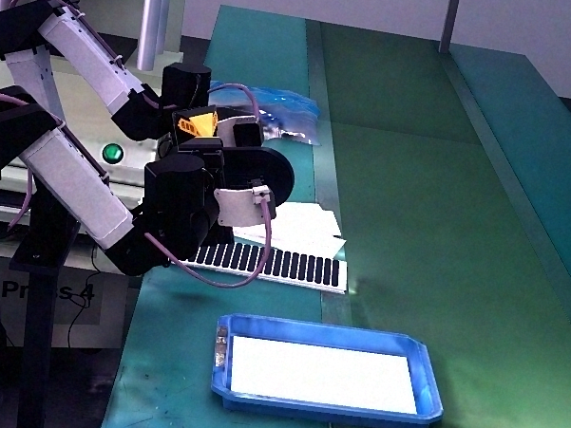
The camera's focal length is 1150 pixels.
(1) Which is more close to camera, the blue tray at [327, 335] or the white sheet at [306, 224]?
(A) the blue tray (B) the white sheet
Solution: (A)
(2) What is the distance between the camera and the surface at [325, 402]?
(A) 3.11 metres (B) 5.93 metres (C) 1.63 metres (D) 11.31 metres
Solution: (C)
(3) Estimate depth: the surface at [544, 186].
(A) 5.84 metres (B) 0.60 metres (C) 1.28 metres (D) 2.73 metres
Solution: (D)
